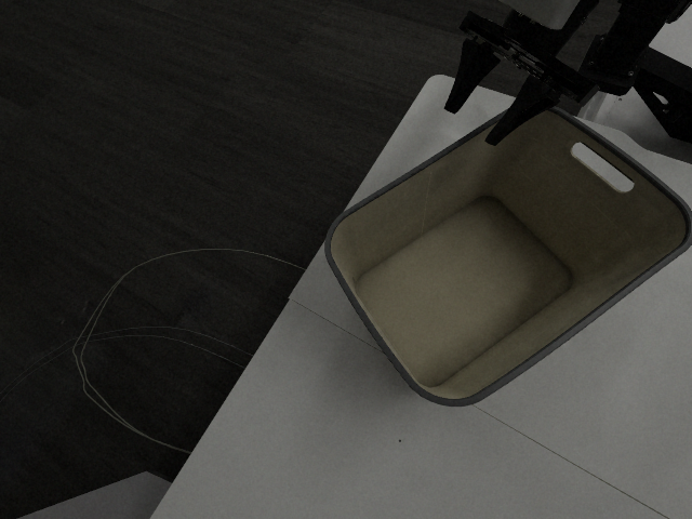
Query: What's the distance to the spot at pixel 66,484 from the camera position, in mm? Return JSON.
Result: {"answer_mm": 1214}
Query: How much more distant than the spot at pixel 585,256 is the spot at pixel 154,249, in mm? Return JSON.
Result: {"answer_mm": 1018}
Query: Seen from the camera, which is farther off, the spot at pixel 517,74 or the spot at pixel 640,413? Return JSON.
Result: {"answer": "spot at pixel 517,74"}
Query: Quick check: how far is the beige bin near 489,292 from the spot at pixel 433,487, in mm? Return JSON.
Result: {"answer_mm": 306}
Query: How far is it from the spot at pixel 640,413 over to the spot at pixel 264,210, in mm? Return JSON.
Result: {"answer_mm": 1406}
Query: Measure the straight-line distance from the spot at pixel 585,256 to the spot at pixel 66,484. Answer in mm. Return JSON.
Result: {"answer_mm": 1768}
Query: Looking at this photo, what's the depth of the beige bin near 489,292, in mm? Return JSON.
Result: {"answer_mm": 557}
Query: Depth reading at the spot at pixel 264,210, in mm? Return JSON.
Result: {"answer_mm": 1539}
